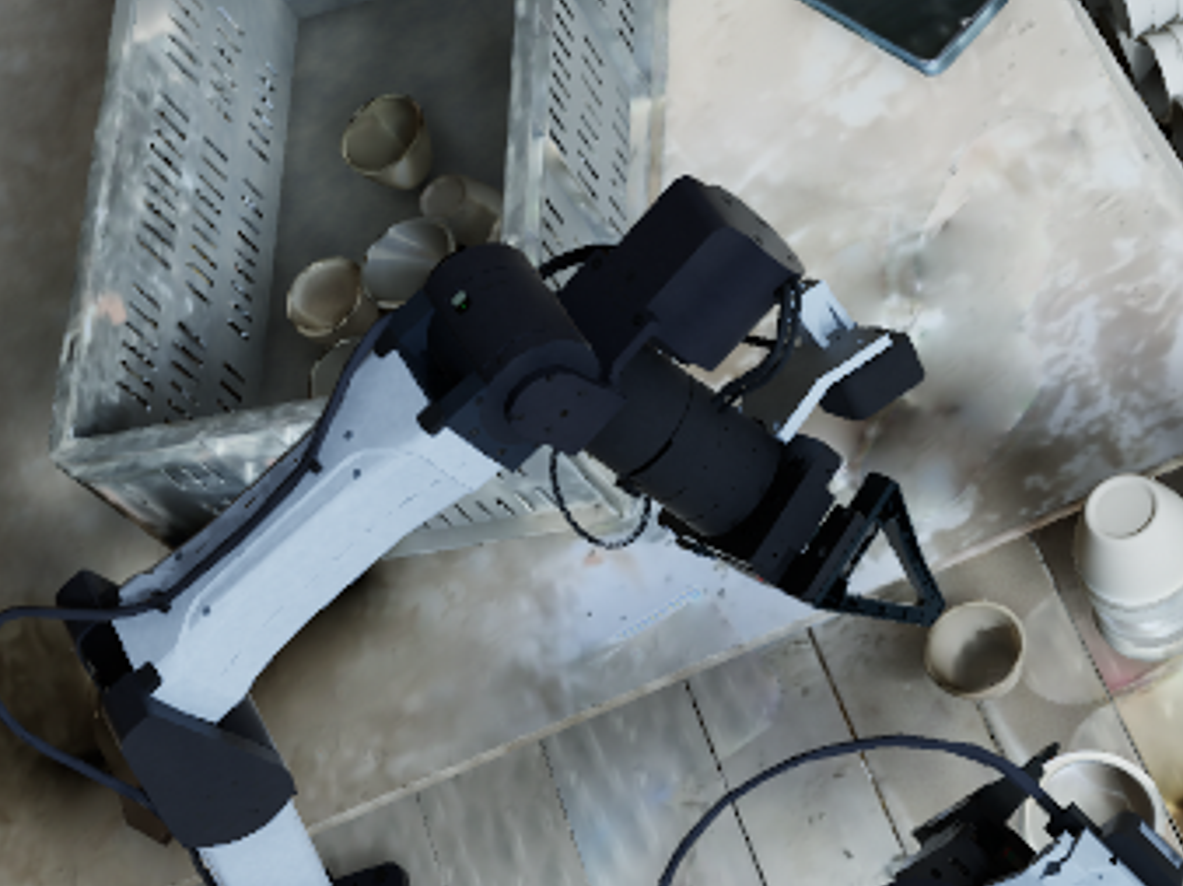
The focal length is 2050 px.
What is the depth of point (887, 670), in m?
1.26
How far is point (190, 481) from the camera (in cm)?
134.4
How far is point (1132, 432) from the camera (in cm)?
122.5
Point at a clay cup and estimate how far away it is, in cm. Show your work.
Location: (1163, 548)
Opposite edges: (1137, 477), (1137, 604)
Size in the image = 604 - 477 = 127 px
Actual size ≈ 7.0 cm
Depth = focal length · actual size / size in the image = 2050 · 7.0 / 127 = 113.0 cm
